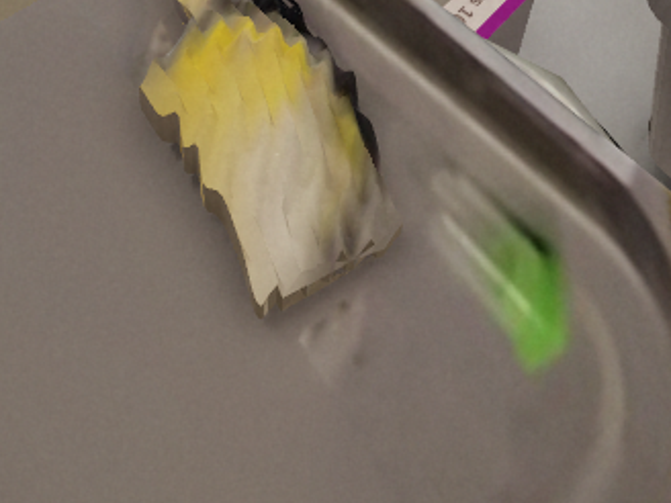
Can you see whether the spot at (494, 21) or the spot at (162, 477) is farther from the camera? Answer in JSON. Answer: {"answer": "spot at (494, 21)"}
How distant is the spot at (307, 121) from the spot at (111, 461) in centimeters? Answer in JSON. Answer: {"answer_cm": 8.1}
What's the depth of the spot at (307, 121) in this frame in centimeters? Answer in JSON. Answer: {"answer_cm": 25.3}
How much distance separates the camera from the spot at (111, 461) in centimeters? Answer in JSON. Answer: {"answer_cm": 21.8}
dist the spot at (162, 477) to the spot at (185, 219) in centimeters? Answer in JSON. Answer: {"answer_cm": 5.6}
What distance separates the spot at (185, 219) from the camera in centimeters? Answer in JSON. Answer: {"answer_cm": 24.7}
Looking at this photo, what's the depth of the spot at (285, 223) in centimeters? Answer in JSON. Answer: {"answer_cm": 24.0}
